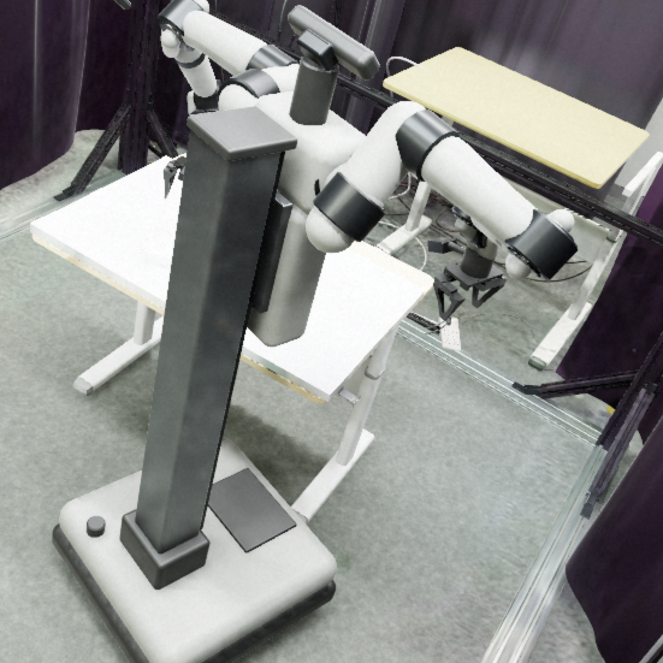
Estimate the distance between the camera and the point at [259, 242]. A rough figure will do. Use a full sentence.
=> The z-distance from the camera to the point at [259, 242] is 1.4m.
Estimate the distance between the camera and the point at [107, 258]. A rough figure will do. Use a full sentence.
=> The z-distance from the camera to the point at [107, 258] is 1.9m.
Estimate the distance between the camera and the point at [307, 4]. A rough figure will do. Use a full sentence.
=> The z-distance from the camera to the point at [307, 4] is 3.2m.
Estimate the distance between the camera and the point at [573, 651]. A rough figure will do. Use a full sentence.
=> The z-distance from the camera to the point at [573, 651] is 2.2m.
Estimate the distance between the camera and the point at [516, 185]. A rough figure will do. Use a full sentence.
=> The z-distance from the camera to the point at [516, 185] is 3.2m.
Estimate the distance between the camera and the point at [199, 396]. A rough figure will do. Use a full sentence.
=> The z-distance from the camera to the point at [199, 396] is 1.5m.
Less than 4.1m between the lens and the point at [661, 397]?
=> yes
what is distance between the point at [661, 397] and the point at [307, 4]
A rough figure will do. Use a full sentence.
=> A string stretched from the point at [661, 397] to the point at [307, 4] would measure 1.9m.
